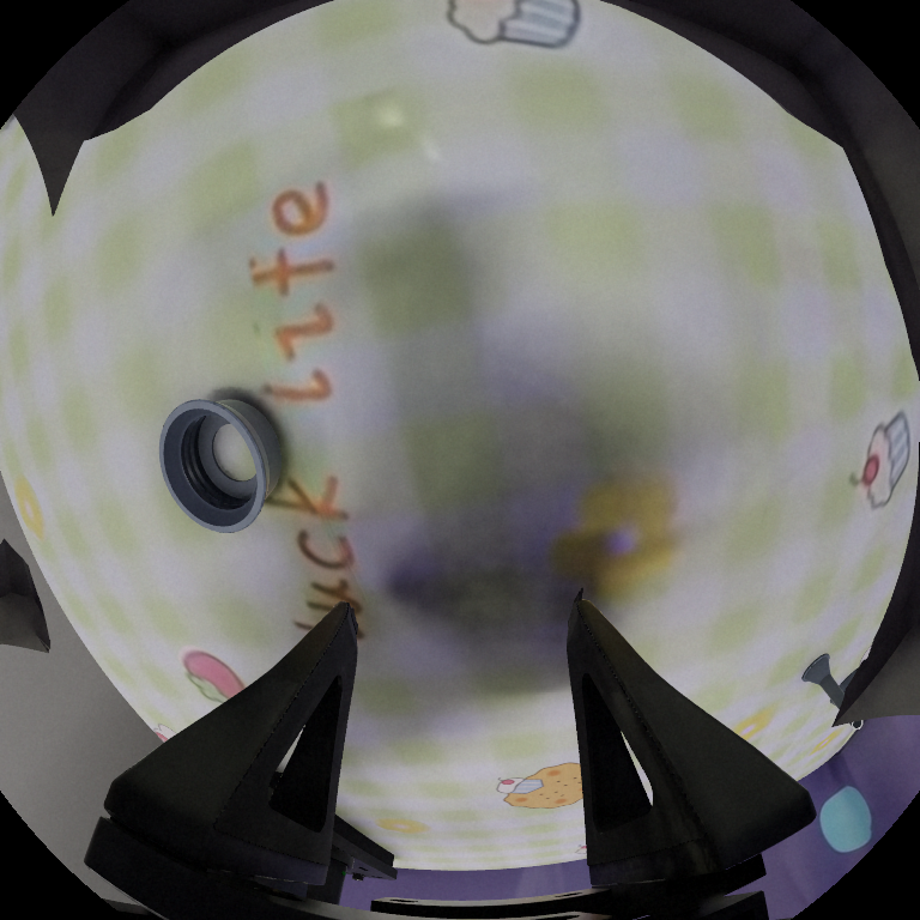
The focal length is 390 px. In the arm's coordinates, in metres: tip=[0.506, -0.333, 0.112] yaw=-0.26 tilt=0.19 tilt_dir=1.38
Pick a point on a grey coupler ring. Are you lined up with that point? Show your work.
Grey coupler ring: at (211, 497)
Where the gripper would land: (464, 589)
Gap right in the image ≈ -0.072 m
Gap up in the image ≈ 0.029 m
Image right, in the arm's axes = (cos(yaw), sin(yaw)) = (cos(-0.26), sin(-0.26)) = (0.966, -0.257)
Image up, in the arm's axes = (-sin(yaw), cos(yaw)) = (0.257, 0.966)
Move = gap right * image right + gap up * image up = -0.072 * (0.966, -0.257) + 0.029 * (0.257, 0.966) = (-0.062, 0.047) m
Target = tip + move = (0.506, -0.333) + (-0.062, 0.047) = (0.444, -0.286) m
Distance to move = sqrt((-0.062)^2 + 0.047^2) = 0.078 m
Lined up (within 0.02 m)? 0.078 >= 0.02, so no
